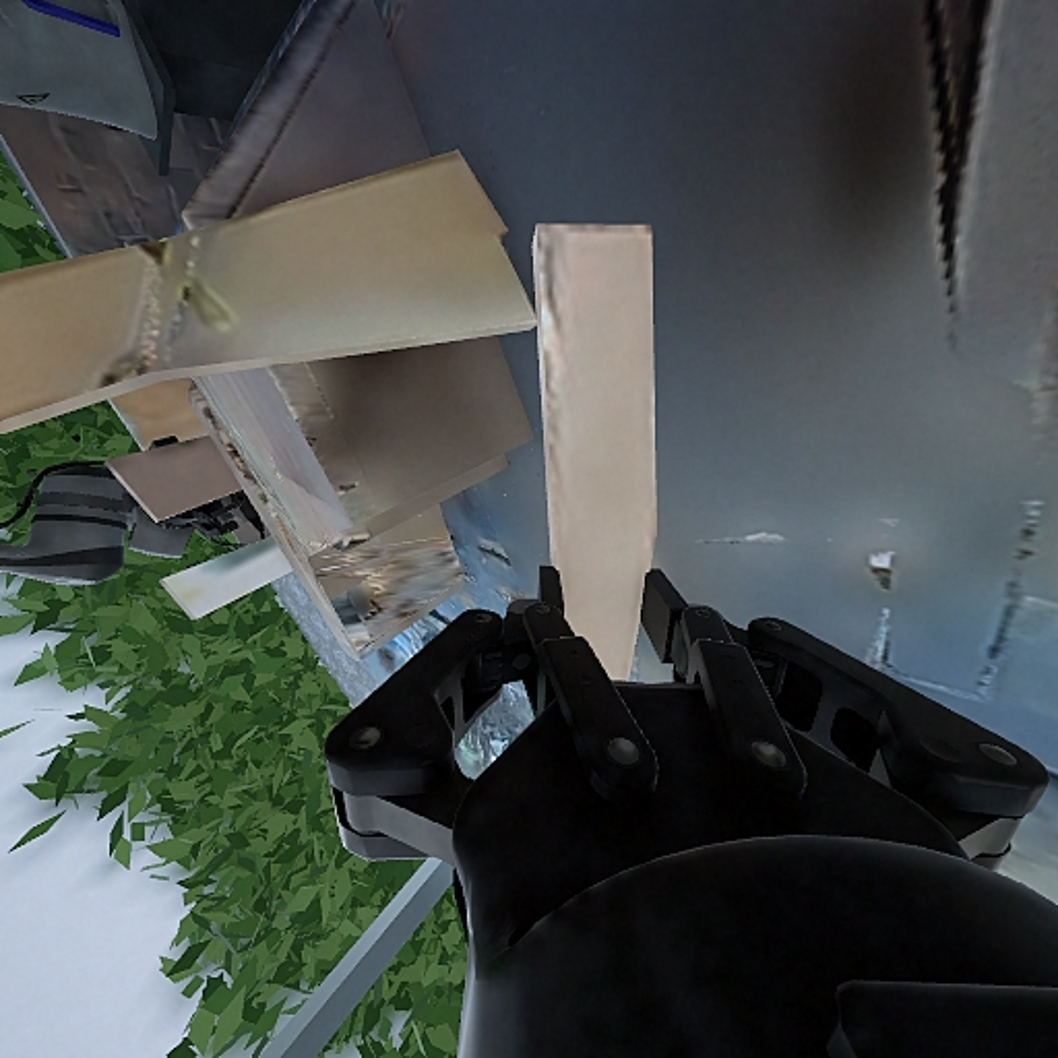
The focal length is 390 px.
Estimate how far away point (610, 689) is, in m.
0.08
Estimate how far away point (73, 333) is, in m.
0.16
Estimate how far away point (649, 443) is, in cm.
14.4
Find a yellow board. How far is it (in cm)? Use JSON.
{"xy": [406, 257], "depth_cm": 21.8}
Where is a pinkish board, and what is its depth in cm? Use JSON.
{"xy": [205, 468], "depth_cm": 42.6}
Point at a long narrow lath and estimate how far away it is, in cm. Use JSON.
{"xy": [612, 563], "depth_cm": 15.9}
